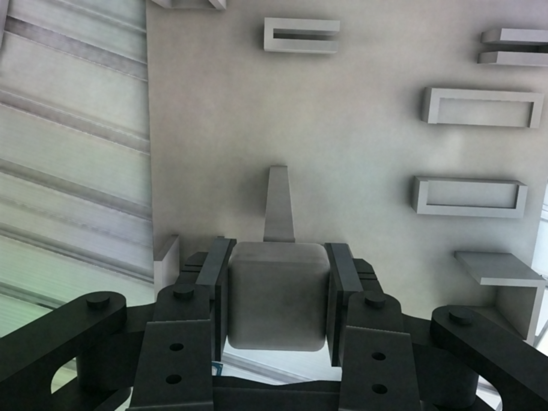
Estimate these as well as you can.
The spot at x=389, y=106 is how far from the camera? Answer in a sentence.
The spot at x=389, y=106 sits about 258 millimetres away.
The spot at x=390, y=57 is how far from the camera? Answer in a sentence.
The spot at x=390, y=57 sits about 252 millimetres away.
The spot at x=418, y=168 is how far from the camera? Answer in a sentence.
The spot at x=418, y=168 sits about 267 millimetres away.
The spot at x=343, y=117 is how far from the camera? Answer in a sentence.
The spot at x=343, y=117 sits about 260 millimetres away.
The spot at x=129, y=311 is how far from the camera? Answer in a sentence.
The spot at x=129, y=311 sits about 117 millimetres away.
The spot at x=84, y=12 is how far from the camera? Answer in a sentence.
The spot at x=84, y=12 sits about 263 millimetres away.
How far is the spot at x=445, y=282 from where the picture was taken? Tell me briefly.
Maybe 284 millimetres.
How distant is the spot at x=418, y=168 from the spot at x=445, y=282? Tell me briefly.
approx 70 millimetres
